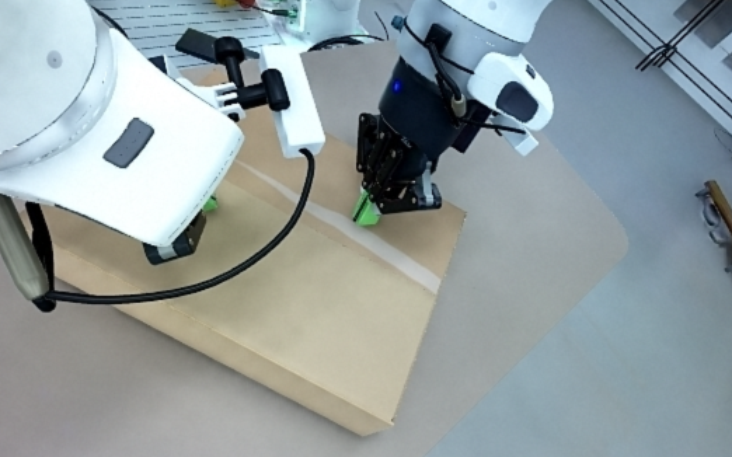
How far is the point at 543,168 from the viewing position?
711mm

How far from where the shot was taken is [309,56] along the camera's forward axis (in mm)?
688

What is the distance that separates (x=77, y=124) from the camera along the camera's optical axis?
0.16 metres

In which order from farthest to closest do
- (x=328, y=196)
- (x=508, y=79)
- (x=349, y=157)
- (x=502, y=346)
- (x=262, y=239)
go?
1. (x=502, y=346)
2. (x=349, y=157)
3. (x=328, y=196)
4. (x=262, y=239)
5. (x=508, y=79)

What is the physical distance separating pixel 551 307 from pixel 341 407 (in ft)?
1.16

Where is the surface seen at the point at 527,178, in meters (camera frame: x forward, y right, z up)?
(0.685, 0.298, 0.092)

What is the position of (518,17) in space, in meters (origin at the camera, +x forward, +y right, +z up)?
(0.235, 0.100, 0.137)

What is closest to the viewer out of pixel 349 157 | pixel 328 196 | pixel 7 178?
pixel 7 178

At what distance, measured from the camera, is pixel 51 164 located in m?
0.16

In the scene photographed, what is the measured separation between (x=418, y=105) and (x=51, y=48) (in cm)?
21.0

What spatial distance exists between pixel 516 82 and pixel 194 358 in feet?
1.28

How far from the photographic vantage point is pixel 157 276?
13.65 inches

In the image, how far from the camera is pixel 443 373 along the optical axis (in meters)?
0.48

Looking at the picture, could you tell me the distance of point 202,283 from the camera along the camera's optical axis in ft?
0.64

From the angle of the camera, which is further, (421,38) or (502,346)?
(502,346)

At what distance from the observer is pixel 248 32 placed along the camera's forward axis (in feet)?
2.85

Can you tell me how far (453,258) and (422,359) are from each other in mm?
149

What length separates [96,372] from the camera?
401 millimetres

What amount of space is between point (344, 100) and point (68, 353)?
0.48 metres

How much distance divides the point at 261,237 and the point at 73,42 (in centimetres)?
24.9

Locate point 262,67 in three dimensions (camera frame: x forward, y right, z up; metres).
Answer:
(0.247, -0.063, 0.101)

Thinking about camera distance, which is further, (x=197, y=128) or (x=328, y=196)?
(x=328, y=196)

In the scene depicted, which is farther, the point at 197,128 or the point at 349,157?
the point at 349,157
